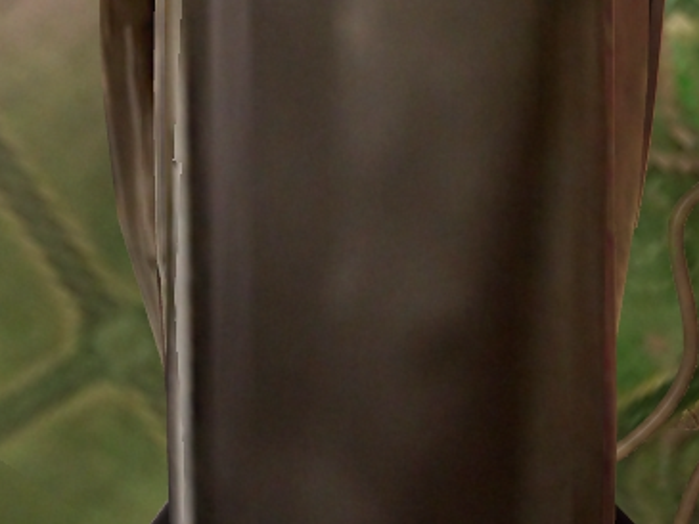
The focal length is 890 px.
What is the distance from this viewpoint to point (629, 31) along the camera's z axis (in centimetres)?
14.6

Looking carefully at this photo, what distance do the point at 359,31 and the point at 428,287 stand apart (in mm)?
15

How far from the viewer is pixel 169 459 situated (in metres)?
0.057

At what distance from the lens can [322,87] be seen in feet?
0.165

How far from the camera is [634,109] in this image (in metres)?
0.149

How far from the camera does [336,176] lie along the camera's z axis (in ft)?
0.167

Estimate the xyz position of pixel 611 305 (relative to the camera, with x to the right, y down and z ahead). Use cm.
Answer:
(1.6, 0.3, 5.5)

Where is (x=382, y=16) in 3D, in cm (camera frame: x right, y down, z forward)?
(0.2, -1.4, 5.0)

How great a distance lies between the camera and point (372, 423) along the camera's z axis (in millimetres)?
53

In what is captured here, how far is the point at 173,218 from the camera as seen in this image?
54mm

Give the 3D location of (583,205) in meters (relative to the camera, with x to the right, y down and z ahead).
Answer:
(0.014, -0.003, 0.052)

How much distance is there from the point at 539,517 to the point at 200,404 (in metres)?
0.021

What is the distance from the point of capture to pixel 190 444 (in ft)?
0.180

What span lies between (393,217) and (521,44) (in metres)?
0.012

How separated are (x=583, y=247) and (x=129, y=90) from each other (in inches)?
4.14

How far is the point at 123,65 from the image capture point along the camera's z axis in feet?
0.467

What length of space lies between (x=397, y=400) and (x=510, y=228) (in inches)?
0.47
